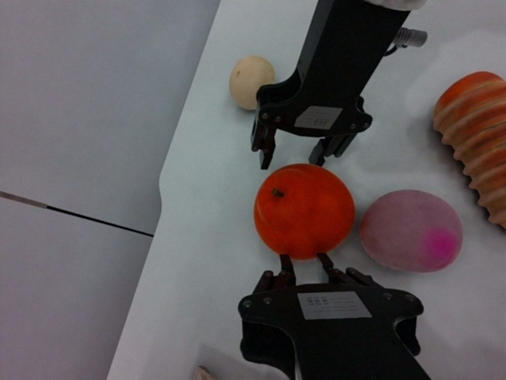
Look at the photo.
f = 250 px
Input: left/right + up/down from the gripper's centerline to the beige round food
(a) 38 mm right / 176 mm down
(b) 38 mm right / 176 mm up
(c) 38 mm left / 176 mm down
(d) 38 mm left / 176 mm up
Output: d
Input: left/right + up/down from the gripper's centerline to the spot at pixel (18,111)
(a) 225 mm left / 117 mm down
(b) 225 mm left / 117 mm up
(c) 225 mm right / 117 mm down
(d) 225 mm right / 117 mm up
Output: b
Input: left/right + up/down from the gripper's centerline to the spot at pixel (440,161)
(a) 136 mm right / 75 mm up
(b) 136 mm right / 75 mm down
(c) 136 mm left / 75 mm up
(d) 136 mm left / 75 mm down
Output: a
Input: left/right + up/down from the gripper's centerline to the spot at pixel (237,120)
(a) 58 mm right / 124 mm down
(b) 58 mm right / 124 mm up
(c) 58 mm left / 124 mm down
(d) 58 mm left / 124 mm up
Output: d
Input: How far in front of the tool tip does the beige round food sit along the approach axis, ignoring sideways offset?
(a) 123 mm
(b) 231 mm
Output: a
